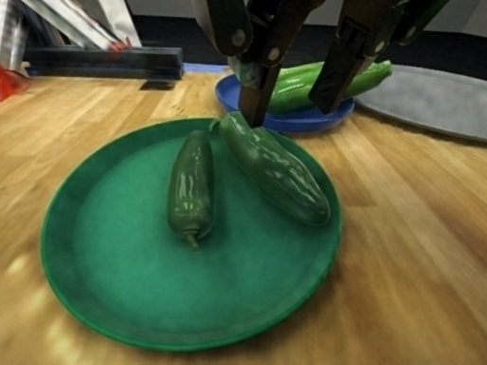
width (the small pepper located at (181, 197)) ... 2.9cm
camera range to the small pepper located at (181, 197) ... 12.2cm
the grey round pizza pan depth estimate ... 36.3cm
